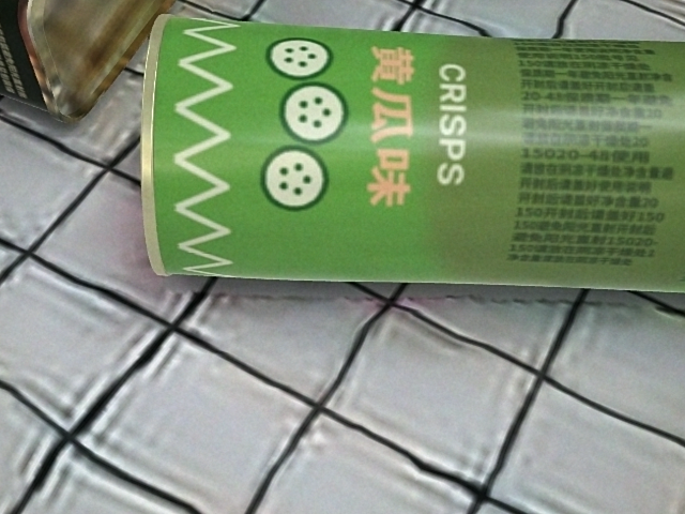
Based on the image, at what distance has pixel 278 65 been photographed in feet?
0.739

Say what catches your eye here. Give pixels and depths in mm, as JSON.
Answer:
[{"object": "green chips can", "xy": [226, 189], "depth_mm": 222}]

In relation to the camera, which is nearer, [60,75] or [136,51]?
[60,75]

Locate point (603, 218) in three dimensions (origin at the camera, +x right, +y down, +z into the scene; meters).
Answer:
(0.060, -0.009, 0.225)

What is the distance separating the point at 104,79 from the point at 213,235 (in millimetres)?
106

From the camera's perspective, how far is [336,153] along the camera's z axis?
0.221m

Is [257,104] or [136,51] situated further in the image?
[136,51]

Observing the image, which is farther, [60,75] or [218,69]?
[60,75]

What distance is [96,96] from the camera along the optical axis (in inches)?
12.02

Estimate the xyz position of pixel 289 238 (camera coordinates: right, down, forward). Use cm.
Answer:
(-1.3, -0.4, 22.9)

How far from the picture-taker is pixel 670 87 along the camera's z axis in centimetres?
22.5

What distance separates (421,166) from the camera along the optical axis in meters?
0.221

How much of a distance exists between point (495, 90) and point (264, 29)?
0.191 ft

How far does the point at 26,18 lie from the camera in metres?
0.258

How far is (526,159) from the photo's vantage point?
22.1cm

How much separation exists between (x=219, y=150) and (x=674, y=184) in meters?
0.104

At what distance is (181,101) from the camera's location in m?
0.221

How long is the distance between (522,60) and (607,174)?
0.034 metres
